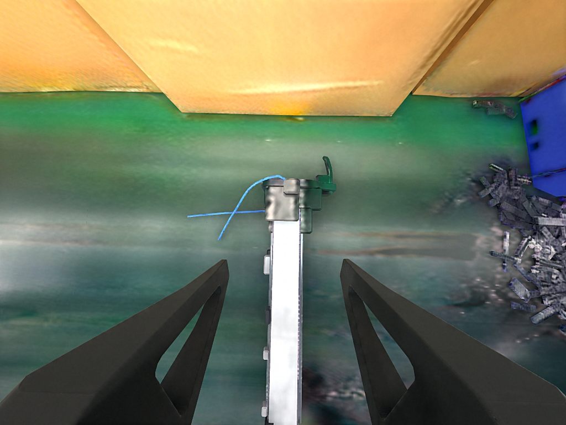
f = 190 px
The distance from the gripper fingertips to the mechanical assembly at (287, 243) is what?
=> ~7 cm.
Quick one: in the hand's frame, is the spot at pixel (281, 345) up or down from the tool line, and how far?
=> Down by 11 cm.
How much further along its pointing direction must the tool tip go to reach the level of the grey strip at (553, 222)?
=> ~12 cm.
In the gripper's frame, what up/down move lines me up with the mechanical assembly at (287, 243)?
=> Down by 3 cm.
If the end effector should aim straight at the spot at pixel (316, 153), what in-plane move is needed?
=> Right by 4 cm; up by 4 cm.
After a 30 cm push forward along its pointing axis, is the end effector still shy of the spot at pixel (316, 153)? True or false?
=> False.
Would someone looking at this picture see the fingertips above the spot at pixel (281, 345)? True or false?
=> True.
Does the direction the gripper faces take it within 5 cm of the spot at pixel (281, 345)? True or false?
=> False.
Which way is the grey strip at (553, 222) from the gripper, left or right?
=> Right.
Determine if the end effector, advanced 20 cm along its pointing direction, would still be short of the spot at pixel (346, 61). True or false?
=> False.
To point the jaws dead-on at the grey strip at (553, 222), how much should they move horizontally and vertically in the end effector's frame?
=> Right by 33 cm; down by 4 cm.
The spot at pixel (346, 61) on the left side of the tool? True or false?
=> False.
